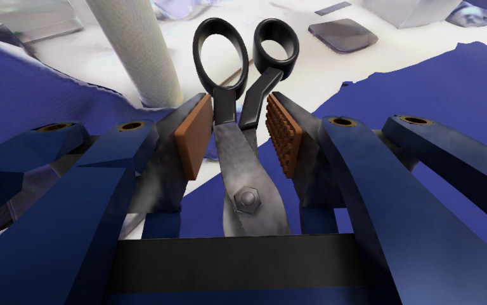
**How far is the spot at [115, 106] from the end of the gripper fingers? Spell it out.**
Two hundred forty millimetres.

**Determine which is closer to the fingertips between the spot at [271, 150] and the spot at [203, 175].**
The spot at [271, 150].

